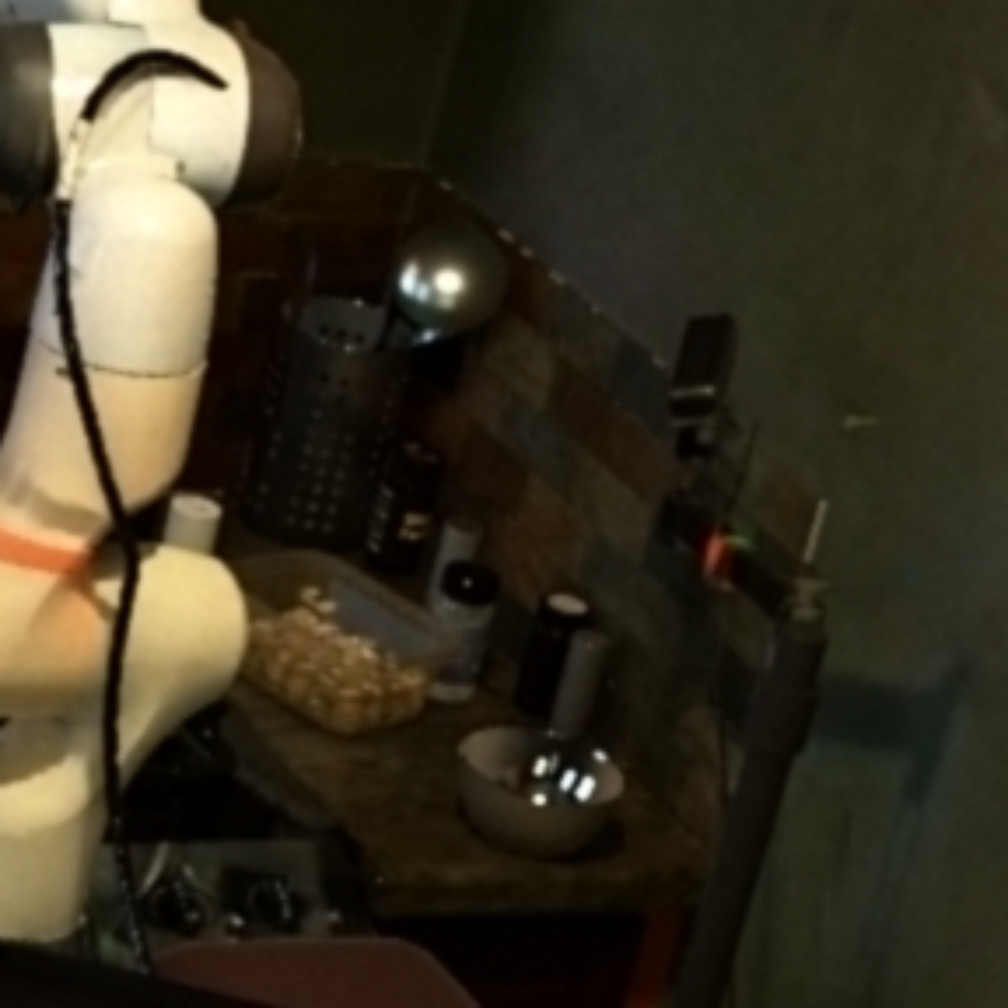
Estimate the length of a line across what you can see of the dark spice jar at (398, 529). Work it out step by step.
Actual size ≈ 7.8 cm
Edges: (388, 573), (410, 483)
Size in the image = sqrt((410 - 388)^2 + (573 - 483)^2) = 93 px
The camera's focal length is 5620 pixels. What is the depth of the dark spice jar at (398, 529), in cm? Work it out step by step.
Distance from the camera = focal length * actual size / size in the image = 5620 * 7.8 / 93 = 471.4 cm
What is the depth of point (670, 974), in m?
4.216
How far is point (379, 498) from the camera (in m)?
4.490
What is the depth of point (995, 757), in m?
3.858
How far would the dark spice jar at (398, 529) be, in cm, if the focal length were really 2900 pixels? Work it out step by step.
Distance from the camera = focal length * actual size / size in the image = 2900 * 7.8 / 93 = 243.2 cm
